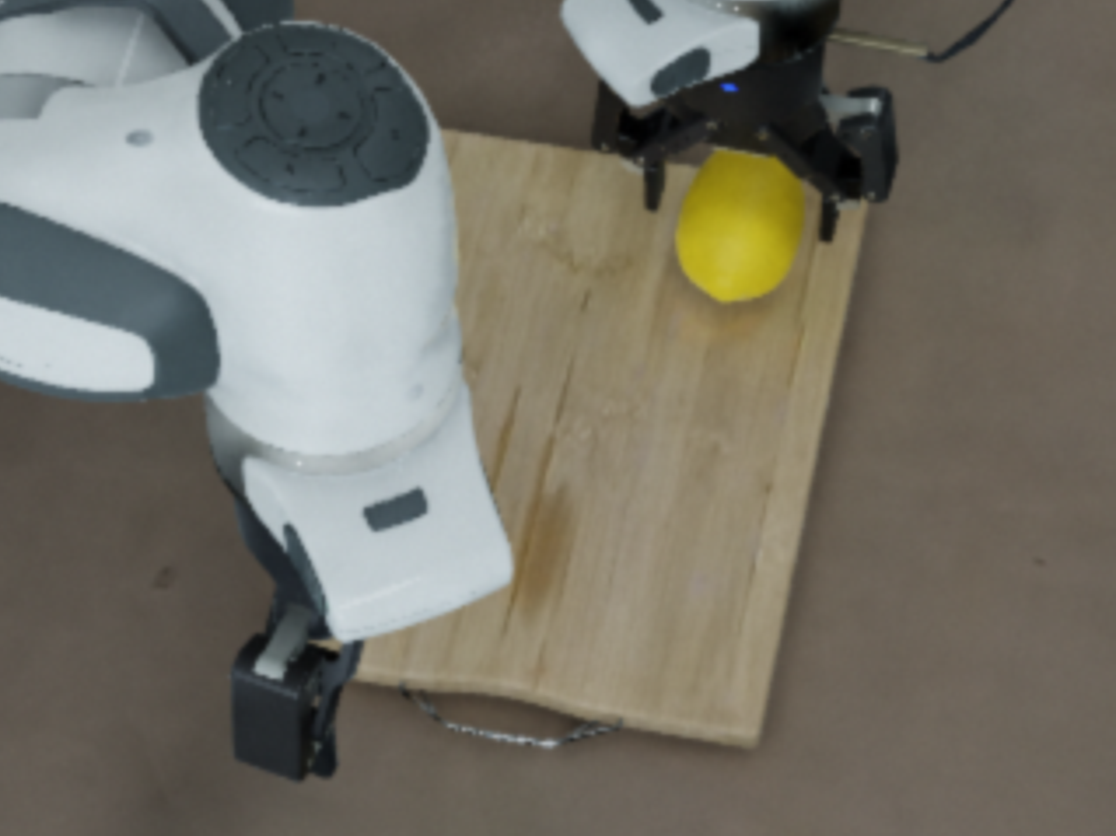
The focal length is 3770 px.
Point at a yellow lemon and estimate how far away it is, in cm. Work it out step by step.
Pixel: (718, 250)
Endpoints: (679, 215), (800, 239)
Size in the image = √((800 - 679)² + (239 - 215)²) = 123 px
Actual size ≈ 6.2 cm
Depth = focal length × actual size / size in the image = 3770 × 6.2 / 123 = 190.0 cm
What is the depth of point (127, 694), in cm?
181.1
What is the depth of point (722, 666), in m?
1.79
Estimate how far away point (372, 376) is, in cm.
120.1
